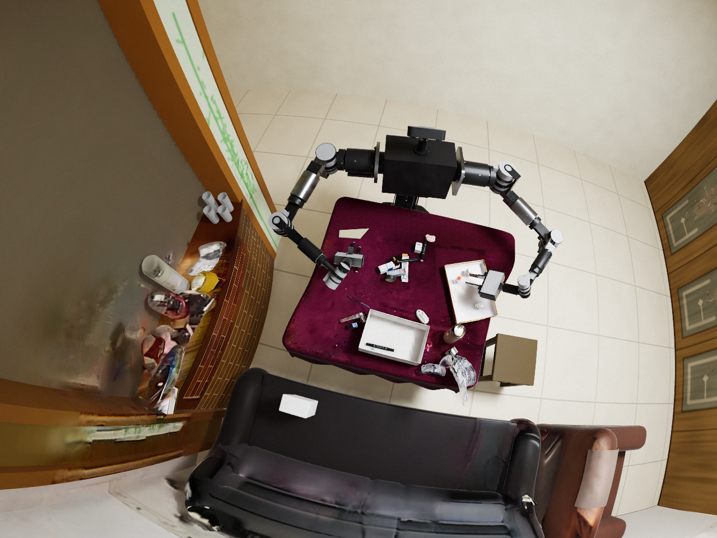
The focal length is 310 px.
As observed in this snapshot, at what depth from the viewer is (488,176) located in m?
1.359

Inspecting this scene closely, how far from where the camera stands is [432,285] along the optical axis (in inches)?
62.61

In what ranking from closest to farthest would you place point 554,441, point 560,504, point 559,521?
1. point 559,521
2. point 560,504
3. point 554,441

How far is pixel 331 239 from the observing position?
1.697 m

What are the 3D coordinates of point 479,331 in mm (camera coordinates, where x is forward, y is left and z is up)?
(1489, -619, -319)

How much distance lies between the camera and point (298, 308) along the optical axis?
1547mm

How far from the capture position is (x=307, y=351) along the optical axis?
146.4cm

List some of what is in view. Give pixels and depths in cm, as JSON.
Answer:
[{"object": "open shoe box", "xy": [400, 336], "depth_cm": 148.5}, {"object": "white carton", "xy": [288, 402], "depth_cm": 142.3}, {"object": "pale cloth", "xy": [598, 490], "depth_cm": 97.8}, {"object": "brown stool", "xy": [521, 353], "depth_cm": 172.0}, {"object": "crumpled plastic bag", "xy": [461, 364], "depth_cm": 132.4}]

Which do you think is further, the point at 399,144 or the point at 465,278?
the point at 465,278

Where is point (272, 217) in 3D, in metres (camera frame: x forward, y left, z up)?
(1.284, 0.367, 0.221)

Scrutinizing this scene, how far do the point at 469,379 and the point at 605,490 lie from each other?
1077mm

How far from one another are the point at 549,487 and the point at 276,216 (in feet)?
7.076

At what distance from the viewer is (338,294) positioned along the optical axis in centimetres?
157.4

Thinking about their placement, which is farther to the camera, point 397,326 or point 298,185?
point 397,326

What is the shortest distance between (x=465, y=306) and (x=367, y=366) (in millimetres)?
588

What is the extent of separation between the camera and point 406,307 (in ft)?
5.074

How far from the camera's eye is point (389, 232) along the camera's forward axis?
1710 mm

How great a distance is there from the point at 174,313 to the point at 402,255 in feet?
3.967
